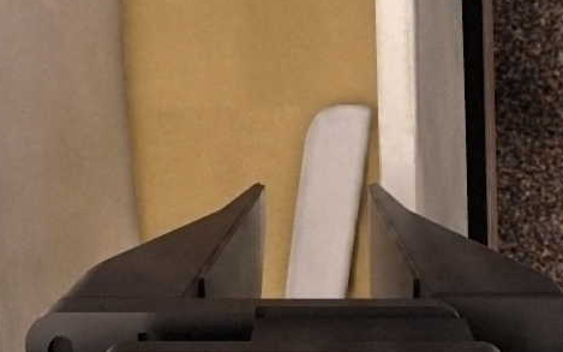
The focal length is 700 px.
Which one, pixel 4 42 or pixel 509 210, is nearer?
pixel 4 42

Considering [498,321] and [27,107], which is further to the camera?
[27,107]

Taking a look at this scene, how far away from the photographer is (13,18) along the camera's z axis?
0.914 feet

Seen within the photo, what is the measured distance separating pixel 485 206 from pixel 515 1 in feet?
1.095

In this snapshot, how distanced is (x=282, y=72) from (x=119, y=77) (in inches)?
3.27

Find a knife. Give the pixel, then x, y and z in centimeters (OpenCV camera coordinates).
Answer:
[309,263], at (1.3, 4.0, 32.5)

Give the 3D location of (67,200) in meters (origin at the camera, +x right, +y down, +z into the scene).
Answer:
(-0.092, 0.010, 0.312)

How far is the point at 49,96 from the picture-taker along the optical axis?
11.78 inches

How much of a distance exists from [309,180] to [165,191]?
7.8 cm

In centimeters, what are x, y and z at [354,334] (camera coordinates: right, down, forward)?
(1.0, 2.1, 9.2)

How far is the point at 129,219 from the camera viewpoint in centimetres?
35.7

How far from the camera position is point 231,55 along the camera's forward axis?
0.330m

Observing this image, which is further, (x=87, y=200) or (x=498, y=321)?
(x=87, y=200)

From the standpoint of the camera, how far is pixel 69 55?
0.310 metres

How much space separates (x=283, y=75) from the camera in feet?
1.057

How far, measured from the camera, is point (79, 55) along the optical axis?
0.317m

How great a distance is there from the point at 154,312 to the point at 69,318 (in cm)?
1.2

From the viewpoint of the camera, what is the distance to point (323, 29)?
0.313m
